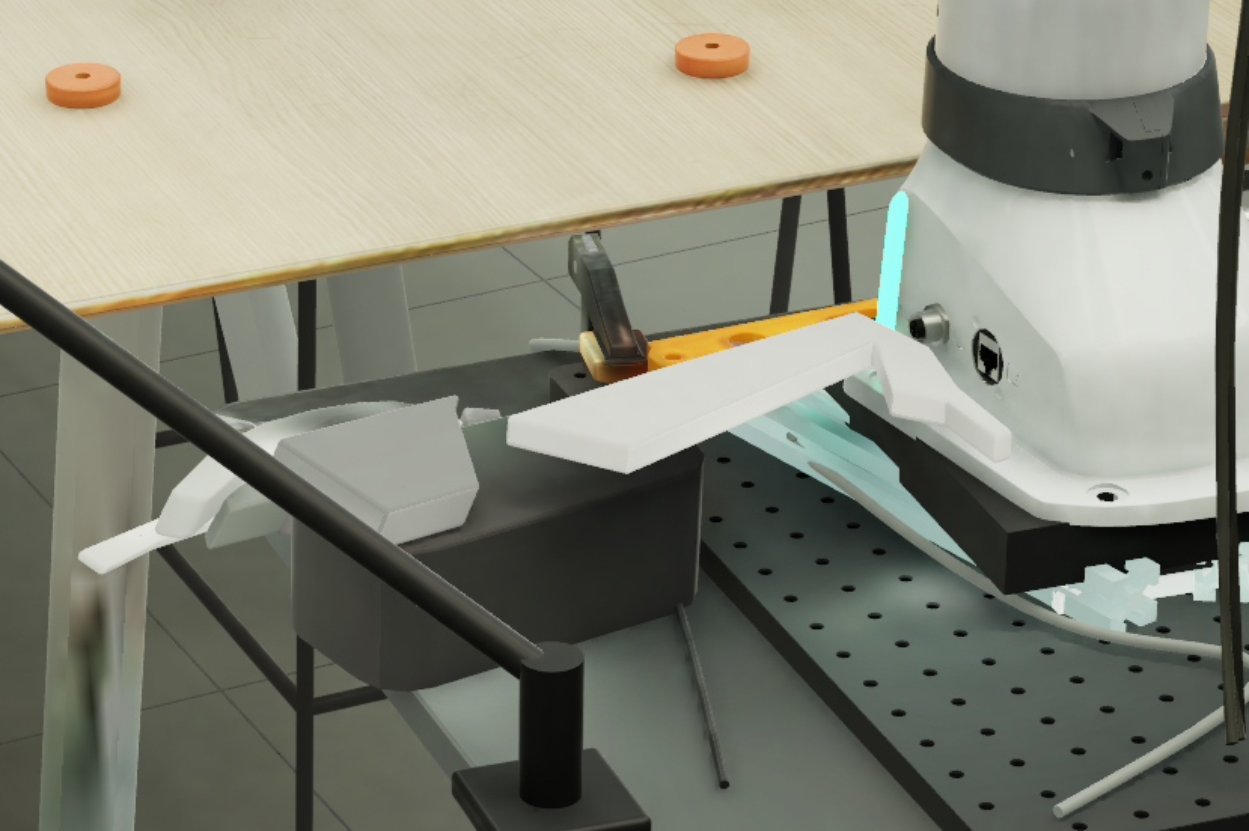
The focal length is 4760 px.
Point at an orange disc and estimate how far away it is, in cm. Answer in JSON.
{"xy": [710, 59], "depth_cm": 231.6}
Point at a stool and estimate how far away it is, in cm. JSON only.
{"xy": [299, 699], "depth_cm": 338.6}
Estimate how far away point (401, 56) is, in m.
2.356
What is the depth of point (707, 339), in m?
2.104
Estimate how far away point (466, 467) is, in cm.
189.1
